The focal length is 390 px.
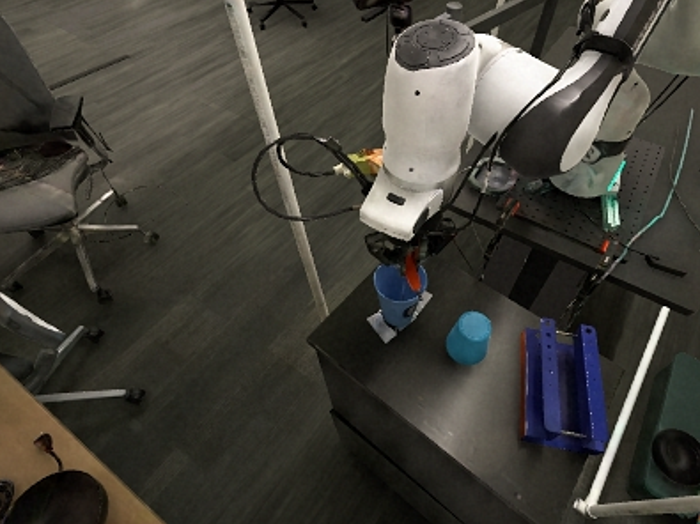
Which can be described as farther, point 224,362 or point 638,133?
point 224,362

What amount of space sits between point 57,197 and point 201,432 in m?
1.107

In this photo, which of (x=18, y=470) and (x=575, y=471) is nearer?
(x=575, y=471)

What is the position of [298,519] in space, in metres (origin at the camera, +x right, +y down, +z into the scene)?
(-0.166, 0.900, 1.415)

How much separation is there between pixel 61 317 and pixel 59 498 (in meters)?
1.351

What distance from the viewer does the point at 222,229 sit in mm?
2227

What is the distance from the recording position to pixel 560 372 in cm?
67.4

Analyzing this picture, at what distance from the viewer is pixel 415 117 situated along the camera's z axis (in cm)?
35.0

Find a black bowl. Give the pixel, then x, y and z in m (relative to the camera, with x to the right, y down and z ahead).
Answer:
[57, 517], at (-0.554, 0.494, 0.836)

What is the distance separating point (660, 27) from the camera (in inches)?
22.50

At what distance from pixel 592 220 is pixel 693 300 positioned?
250 mm

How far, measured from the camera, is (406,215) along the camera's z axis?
1.353 feet

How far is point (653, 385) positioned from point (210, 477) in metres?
1.827

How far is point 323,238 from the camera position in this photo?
2150mm

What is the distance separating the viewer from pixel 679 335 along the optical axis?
1682 mm

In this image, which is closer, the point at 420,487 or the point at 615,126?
the point at 615,126

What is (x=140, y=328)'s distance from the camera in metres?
1.904

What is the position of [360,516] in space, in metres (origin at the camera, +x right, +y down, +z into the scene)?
(0.049, 0.896, 1.402)
